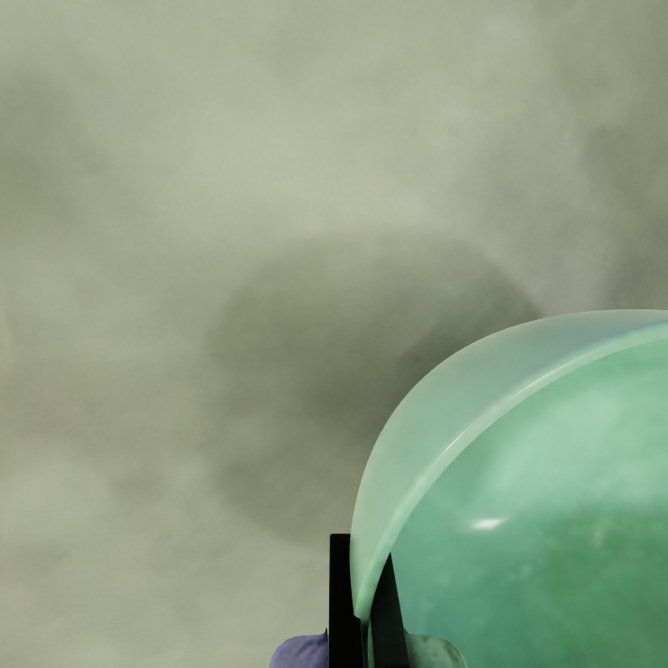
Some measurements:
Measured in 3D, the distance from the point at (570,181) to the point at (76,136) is 7 inches.
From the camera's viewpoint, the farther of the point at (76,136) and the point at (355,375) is the point at (355,375).
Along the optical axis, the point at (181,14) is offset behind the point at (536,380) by 2 inches.
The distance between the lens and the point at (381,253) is 6 inches.
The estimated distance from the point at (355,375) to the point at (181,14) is 6 inches.
